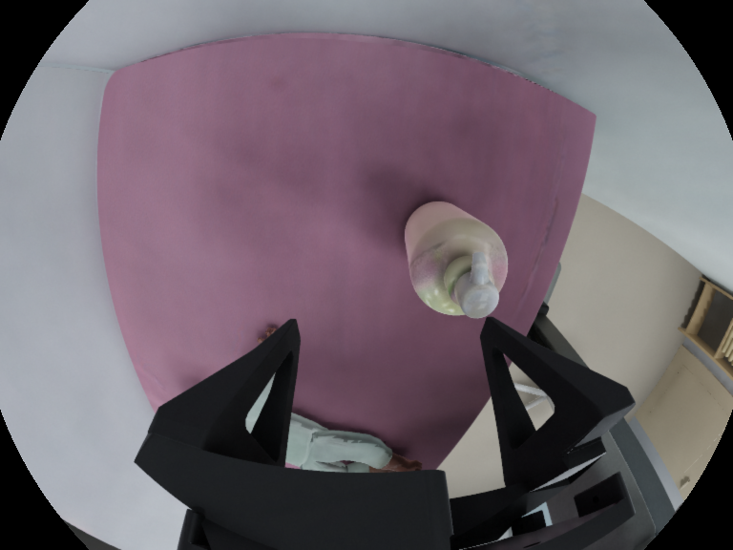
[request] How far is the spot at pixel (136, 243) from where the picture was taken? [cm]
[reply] That's 36.2 cm.
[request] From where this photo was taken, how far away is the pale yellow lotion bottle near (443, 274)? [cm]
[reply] Its depth is about 18.7 cm.
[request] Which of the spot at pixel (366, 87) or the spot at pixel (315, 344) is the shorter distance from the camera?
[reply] Looks like the spot at pixel (366, 87).
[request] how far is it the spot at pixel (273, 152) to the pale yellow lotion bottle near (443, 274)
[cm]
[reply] I get 24.9 cm.
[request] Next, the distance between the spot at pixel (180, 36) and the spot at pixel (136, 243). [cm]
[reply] 35.4 cm or so.
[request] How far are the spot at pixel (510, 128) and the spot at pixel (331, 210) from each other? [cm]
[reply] I get 23.9 cm.
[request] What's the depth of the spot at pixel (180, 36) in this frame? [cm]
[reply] 20.2 cm, roughly.
